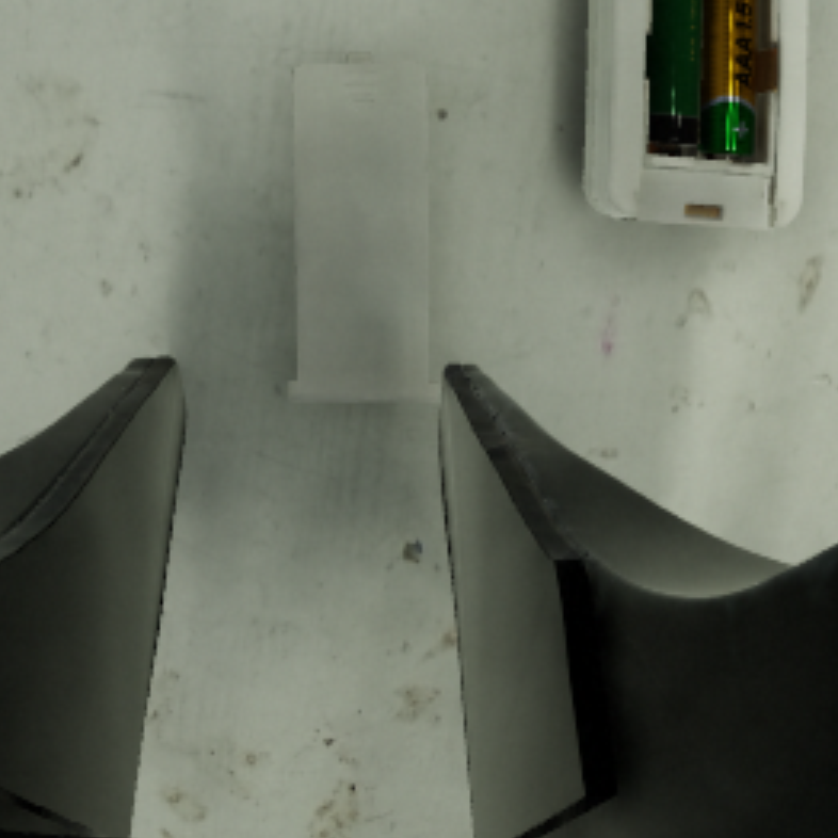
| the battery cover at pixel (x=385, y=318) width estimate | 2.4 centimeters |
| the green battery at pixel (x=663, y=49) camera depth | 15.7 centimeters |
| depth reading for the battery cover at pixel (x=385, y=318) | 18.6 centimeters |
